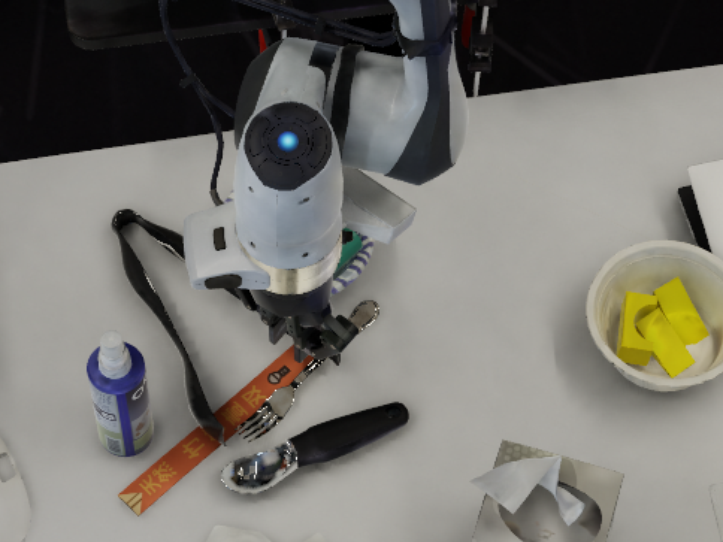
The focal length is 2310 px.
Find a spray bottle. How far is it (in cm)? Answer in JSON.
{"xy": [130, 400], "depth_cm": 201.0}
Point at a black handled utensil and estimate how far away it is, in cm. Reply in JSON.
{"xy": [380, 421], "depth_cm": 211.2}
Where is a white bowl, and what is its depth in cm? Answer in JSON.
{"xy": [647, 263], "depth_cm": 218.2}
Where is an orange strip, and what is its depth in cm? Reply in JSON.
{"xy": [177, 465], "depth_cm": 210.1}
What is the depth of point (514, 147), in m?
2.290
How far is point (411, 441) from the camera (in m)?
2.128
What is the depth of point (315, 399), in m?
2.145
